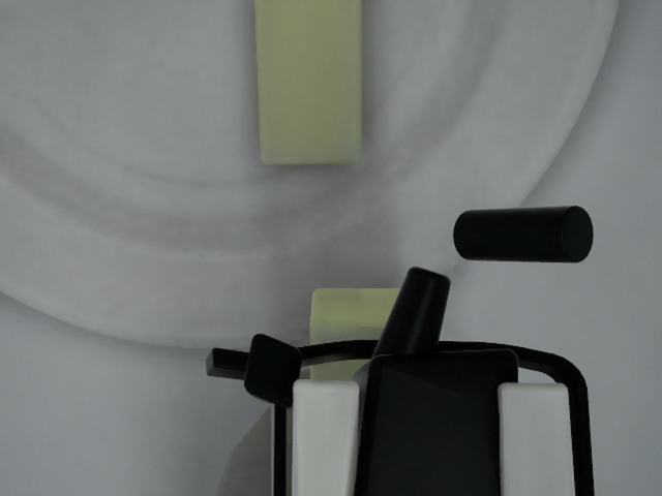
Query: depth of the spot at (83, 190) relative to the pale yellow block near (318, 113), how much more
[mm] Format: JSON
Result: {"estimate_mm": 25}
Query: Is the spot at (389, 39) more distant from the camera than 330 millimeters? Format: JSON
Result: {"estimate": false}
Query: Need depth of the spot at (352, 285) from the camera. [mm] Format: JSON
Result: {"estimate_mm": 167}
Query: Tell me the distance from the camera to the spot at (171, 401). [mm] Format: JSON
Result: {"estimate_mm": 189}
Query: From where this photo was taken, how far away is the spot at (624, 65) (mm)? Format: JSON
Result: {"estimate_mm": 166}
